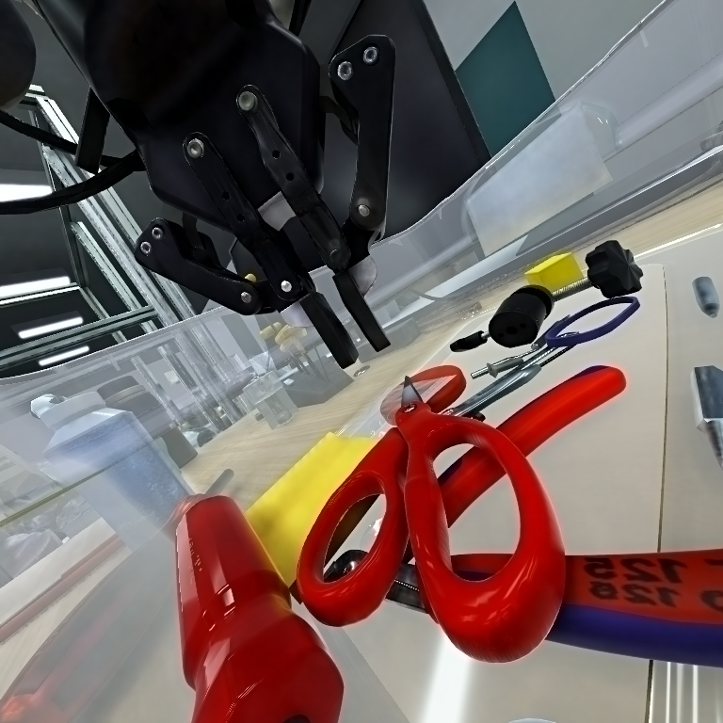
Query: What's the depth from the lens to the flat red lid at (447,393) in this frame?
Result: 14.7 cm
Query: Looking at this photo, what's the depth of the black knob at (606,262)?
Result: 14.2 cm
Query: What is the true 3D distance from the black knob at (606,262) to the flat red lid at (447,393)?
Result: 11.6 cm
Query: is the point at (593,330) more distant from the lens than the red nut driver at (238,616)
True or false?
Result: true
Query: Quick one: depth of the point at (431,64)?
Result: 34.6 cm
